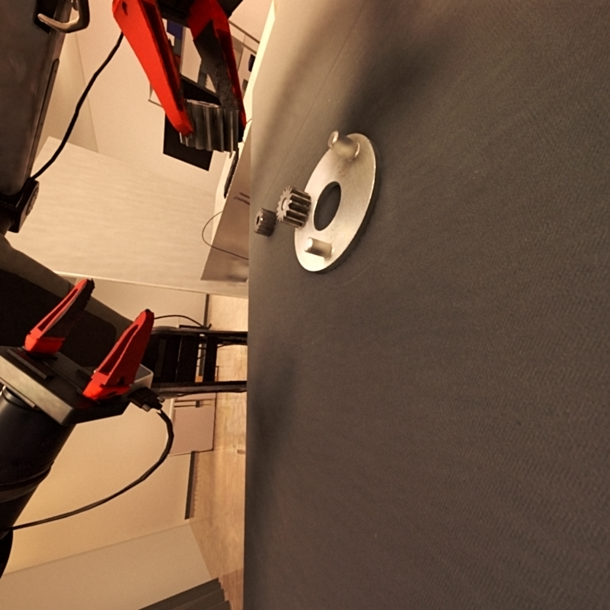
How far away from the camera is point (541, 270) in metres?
0.104

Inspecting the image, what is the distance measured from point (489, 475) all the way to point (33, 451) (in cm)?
30.5

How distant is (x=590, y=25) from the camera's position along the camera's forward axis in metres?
0.102

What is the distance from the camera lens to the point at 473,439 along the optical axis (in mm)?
117

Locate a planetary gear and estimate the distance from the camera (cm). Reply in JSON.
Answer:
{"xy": [214, 128], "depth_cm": 17.2}

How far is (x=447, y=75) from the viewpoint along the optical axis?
15.8 centimetres

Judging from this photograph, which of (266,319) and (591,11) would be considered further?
(266,319)

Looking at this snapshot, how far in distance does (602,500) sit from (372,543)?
12.9 cm

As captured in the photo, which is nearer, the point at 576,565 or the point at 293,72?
the point at 576,565

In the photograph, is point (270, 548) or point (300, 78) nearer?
point (270, 548)

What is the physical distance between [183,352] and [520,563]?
0.699 meters

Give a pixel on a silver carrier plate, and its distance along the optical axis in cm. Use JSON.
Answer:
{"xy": [354, 166], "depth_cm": 21.9}

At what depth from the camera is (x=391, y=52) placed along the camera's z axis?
0.210 m

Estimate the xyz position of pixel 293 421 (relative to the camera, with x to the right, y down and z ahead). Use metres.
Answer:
(-0.012, 0.127, 0.263)

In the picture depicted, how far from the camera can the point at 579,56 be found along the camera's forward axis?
0.103 meters

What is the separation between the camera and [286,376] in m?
0.294

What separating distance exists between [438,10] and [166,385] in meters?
0.746

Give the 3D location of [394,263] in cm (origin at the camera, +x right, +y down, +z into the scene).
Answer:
(6.4, -3.0, 17.4)

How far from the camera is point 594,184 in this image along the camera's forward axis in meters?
0.094
